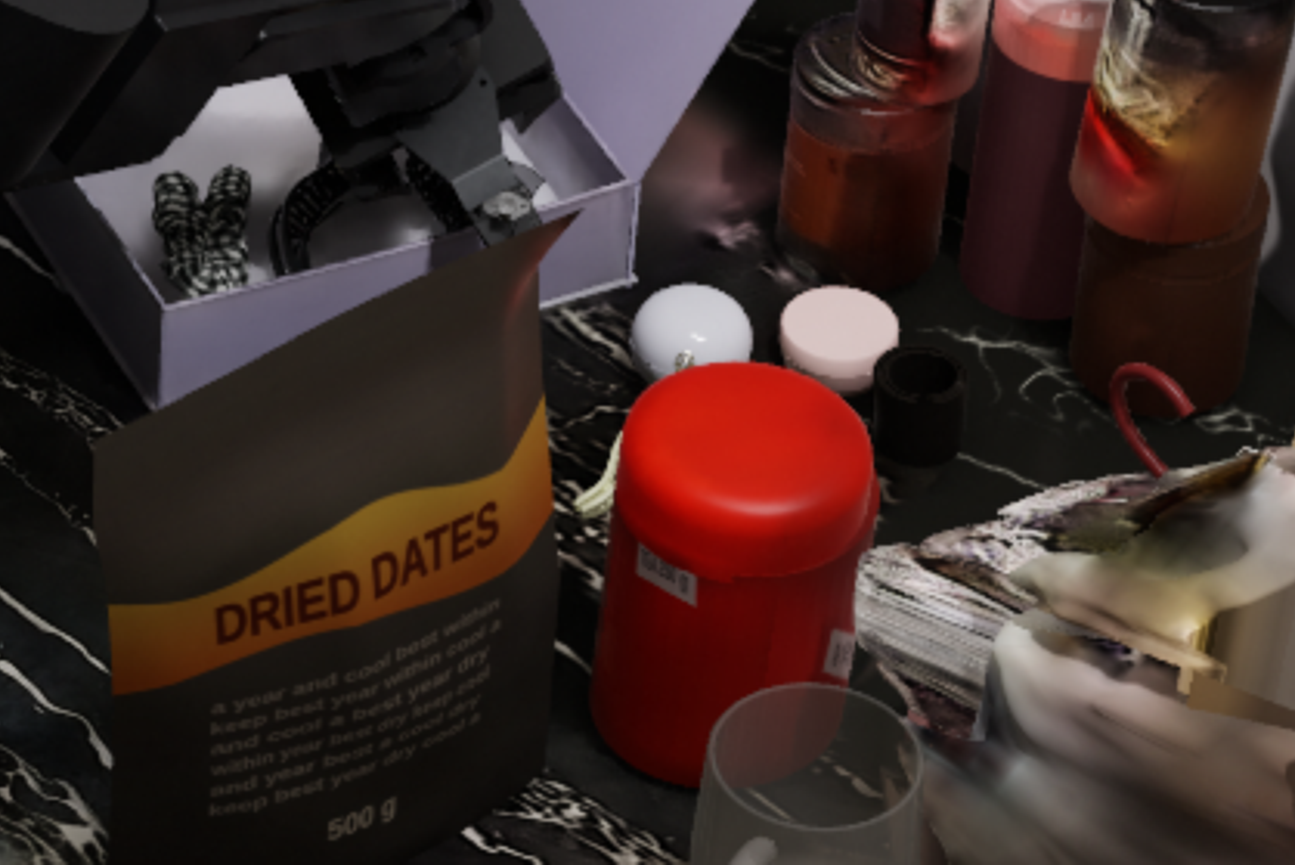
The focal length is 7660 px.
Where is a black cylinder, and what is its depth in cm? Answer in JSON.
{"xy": [930, 413], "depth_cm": 323.3}
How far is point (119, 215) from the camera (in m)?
3.34
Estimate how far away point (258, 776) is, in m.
2.97
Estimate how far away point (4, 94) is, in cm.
287.1
